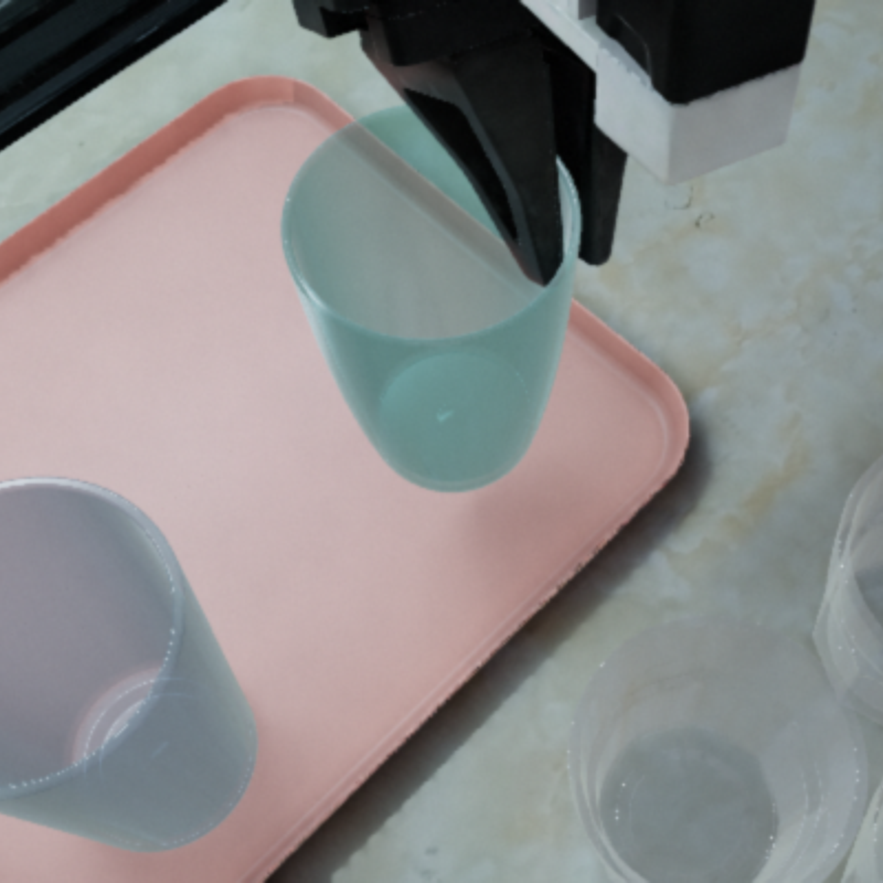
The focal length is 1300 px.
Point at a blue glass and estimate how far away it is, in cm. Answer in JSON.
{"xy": [34, 619], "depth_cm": 39.5}
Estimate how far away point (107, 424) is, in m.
0.50
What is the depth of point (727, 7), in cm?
22.6
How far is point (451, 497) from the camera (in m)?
0.49
